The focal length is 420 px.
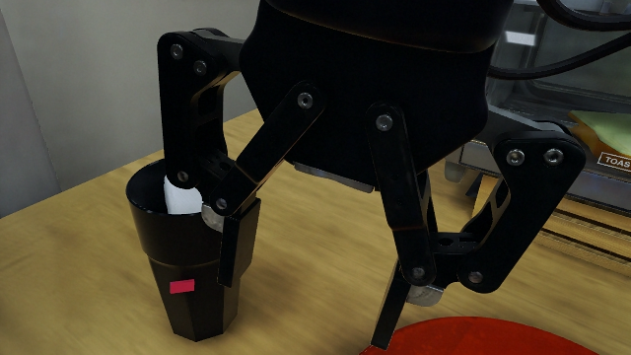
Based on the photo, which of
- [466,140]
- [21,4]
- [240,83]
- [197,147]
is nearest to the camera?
[466,140]

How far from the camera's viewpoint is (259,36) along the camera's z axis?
0.135m

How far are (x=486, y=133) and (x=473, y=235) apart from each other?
4.5 centimetres

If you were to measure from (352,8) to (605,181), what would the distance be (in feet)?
1.202

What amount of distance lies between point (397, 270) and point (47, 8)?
4.079 ft

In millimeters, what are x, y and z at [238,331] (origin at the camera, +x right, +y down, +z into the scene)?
(-61, 122, 330)

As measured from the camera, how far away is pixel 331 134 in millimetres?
141

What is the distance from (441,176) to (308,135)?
0.438 metres

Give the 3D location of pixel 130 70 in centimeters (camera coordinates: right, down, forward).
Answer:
(-57.9, -33.5, 130.6)

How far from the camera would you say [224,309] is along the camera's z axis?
12.15 inches

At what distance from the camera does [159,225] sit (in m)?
0.246

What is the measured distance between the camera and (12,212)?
46.9cm

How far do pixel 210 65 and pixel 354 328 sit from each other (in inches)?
10.26

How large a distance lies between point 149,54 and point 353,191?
109.6 centimetres

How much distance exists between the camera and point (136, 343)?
12.49 inches

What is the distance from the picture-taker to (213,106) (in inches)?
6.68

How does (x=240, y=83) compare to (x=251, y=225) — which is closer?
(x=251, y=225)

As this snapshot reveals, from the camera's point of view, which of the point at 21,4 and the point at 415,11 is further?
the point at 21,4

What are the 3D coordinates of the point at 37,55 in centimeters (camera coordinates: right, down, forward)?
(-71.9, -31.5, 108.0)

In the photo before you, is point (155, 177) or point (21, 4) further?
point (21, 4)

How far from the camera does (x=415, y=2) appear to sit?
9.6 centimetres

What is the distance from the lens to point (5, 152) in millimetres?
444

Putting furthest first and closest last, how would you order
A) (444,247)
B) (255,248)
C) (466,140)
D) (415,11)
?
(255,248) → (444,247) → (466,140) → (415,11)
